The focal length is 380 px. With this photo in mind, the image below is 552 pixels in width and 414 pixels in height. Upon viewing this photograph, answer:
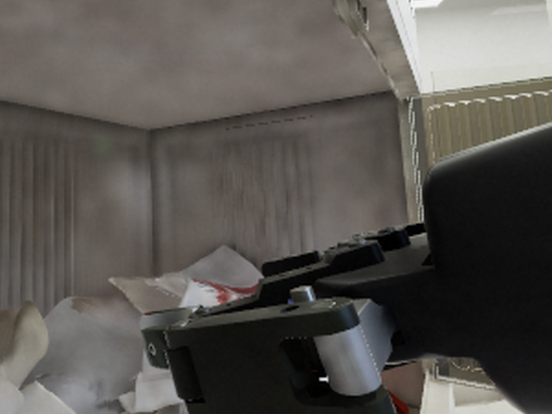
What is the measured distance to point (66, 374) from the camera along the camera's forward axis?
0.693 feet

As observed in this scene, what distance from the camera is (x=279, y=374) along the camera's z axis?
10.2 cm

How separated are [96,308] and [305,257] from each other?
164mm

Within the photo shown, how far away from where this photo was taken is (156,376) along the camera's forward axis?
0.212 m

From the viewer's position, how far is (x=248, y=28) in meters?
0.193

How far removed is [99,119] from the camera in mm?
367

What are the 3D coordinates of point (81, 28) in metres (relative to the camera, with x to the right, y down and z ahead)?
(-0.097, -0.089, 0.162)

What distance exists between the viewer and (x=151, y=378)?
0.689 feet

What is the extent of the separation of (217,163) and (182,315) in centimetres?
29.5

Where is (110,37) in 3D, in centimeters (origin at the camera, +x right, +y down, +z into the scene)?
(-8.8, -9.0, 17.7)

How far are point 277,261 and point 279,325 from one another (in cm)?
13.5

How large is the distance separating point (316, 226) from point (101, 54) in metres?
0.261

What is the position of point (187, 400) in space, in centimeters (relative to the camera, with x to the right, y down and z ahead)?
(-2.9, 5.6, 11.8)

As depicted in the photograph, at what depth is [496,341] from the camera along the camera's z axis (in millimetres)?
110

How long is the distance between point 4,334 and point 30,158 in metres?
0.197

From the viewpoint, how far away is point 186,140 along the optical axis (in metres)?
0.435

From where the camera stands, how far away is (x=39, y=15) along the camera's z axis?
143mm
